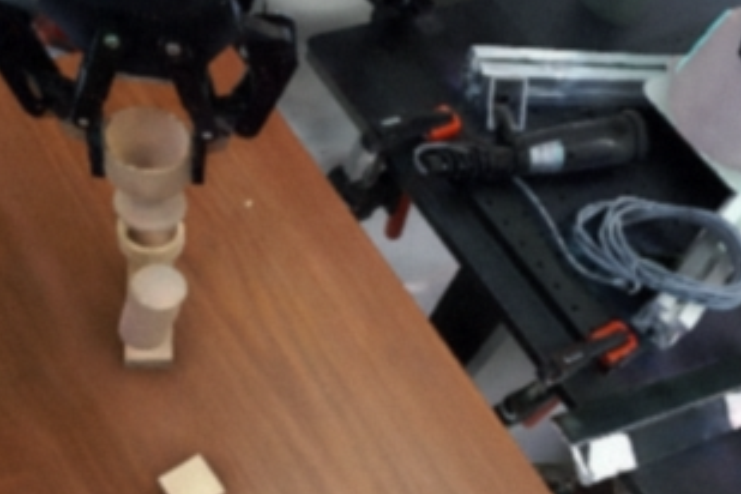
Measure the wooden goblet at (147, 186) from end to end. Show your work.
Physical size ~ 6.9 cm
Edges: (147, 107), (147, 232)
Size in the image = 232 - 107 = 125 px
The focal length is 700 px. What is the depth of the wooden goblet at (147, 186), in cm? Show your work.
Depth = focal length * physical size / size in the image = 700 * 6.9 / 125 = 38.6 cm
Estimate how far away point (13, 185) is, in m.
0.498
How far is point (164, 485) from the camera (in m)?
0.417
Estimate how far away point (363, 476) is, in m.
0.471
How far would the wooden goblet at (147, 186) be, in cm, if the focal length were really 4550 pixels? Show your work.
Depth = focal length * physical size / size in the image = 4550 * 6.9 / 125 = 251.2 cm
